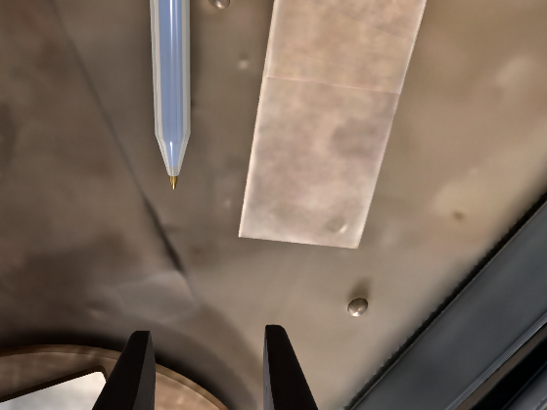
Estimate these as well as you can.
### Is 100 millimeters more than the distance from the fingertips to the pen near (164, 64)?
yes

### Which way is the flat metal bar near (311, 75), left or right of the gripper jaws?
right

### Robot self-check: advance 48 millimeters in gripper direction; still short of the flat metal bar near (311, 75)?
yes

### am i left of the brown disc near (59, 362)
no

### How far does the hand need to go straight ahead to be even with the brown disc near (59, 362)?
45 millimeters

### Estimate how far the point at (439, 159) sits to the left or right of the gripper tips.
67 millimeters right

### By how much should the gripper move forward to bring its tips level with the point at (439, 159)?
75 millimeters

